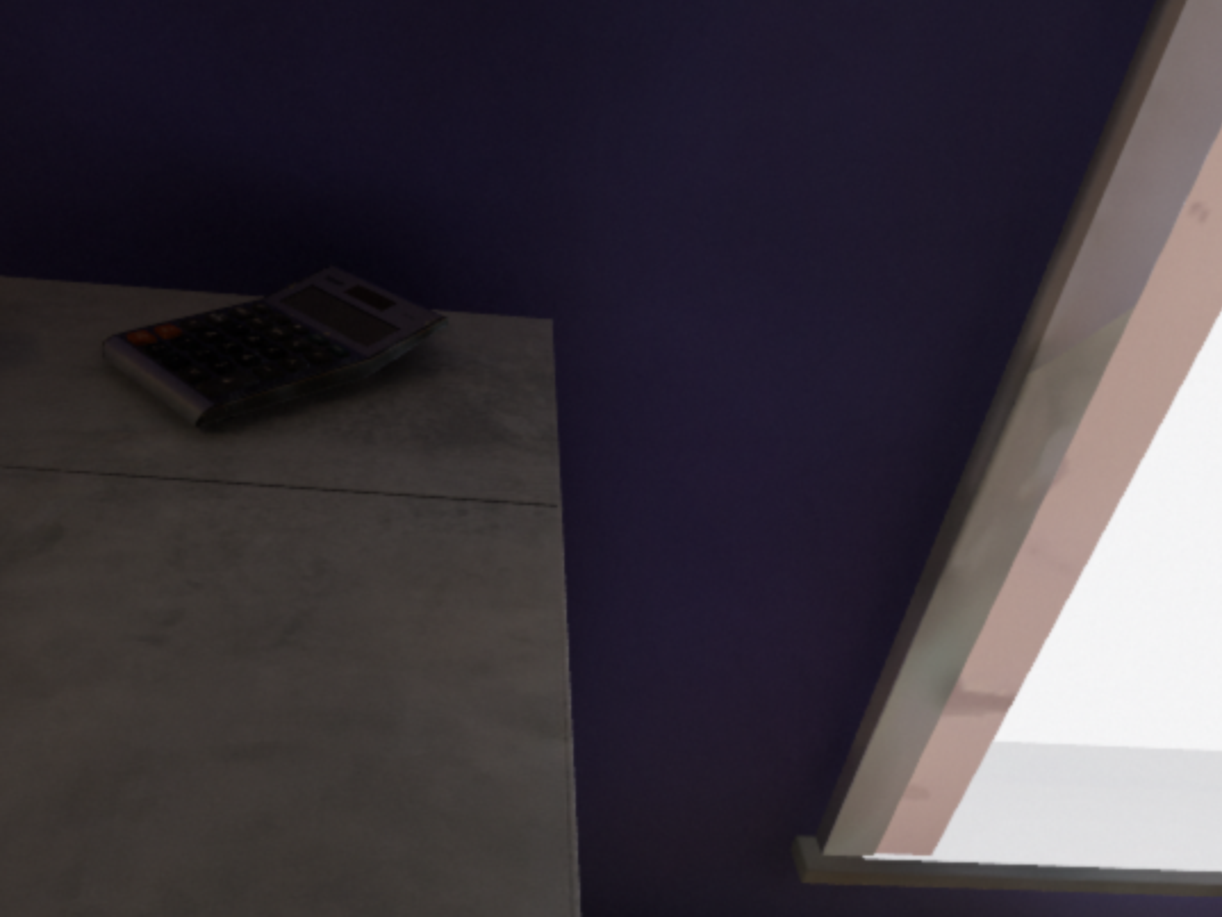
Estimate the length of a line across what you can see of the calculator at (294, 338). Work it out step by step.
Actual span ≈ 14.6 cm
Edge pixels: (143, 387), (411, 301)
Span in the image = √((411 − 143)² + (387 − 301)²) = 281 px
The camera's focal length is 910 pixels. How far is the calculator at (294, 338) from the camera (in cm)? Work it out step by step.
Depth = focal length × actual span ÷ span in the image = 910 × 14.6 ÷ 281 = 47.3 cm
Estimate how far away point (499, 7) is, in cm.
50.2
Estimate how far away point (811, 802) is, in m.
0.885
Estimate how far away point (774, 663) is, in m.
0.781
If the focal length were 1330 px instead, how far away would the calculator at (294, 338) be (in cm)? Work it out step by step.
Depth = focal length × actual span ÷ span in the image = 1330 × 14.6 ÷ 281 = 69.1 cm
